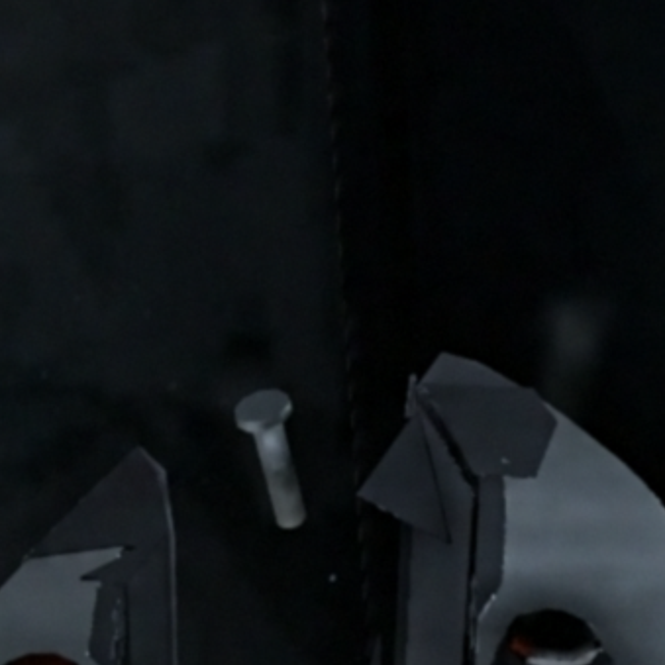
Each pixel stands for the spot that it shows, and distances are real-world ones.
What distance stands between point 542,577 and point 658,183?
0.044 metres

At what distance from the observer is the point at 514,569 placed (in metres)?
0.139

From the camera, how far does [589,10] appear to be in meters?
0.160

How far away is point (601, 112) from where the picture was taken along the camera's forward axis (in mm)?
163

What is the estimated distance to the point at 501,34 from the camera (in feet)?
0.578

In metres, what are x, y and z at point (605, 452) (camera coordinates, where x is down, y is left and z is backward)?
(0.011, -0.026, -0.147)

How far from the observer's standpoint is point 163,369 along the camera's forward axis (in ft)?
0.653

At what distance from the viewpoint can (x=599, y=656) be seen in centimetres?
13.1

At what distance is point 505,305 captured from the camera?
7.53 inches

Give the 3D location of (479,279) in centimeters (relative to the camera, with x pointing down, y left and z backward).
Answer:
(-0.7, -1.9, -19.5)

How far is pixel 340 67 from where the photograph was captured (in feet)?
0.639

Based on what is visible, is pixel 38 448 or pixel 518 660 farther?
pixel 38 448

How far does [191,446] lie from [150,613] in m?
0.044

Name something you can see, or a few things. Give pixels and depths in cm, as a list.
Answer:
- metal fastener (287, 505): 21.1 cm

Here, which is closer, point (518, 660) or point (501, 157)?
point (518, 660)

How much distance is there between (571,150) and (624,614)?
0.054 m

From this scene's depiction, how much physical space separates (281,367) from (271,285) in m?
0.012

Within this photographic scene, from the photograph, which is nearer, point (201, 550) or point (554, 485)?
point (554, 485)
